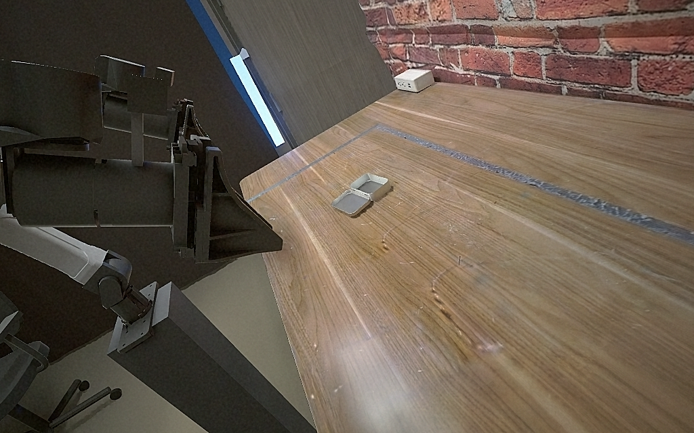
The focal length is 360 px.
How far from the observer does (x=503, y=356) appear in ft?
1.313

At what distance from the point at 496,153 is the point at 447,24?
52.2 cm

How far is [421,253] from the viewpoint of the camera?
0.586 m

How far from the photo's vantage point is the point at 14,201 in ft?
0.844

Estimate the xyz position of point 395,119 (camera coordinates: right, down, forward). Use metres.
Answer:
(0.146, -0.293, 1.095)

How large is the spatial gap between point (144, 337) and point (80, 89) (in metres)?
0.611

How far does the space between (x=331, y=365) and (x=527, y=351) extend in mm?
242

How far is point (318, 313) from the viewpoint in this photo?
577 mm

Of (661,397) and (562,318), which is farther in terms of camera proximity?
(562,318)

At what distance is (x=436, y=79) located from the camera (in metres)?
1.215

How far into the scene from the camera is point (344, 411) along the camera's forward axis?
16.88 inches

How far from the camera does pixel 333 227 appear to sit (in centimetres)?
76.0

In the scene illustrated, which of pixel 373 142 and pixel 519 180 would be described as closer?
pixel 519 180

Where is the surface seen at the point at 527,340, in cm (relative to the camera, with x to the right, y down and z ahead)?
(20.0, 13.8, 40.3)

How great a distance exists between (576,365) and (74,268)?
82.8 cm

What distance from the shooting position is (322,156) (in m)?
1.108

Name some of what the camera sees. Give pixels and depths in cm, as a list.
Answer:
- white power strip (402, 82): 124.1 cm
- silver hinged tin (375, 183): 83.3 cm

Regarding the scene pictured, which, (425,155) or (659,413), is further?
(425,155)
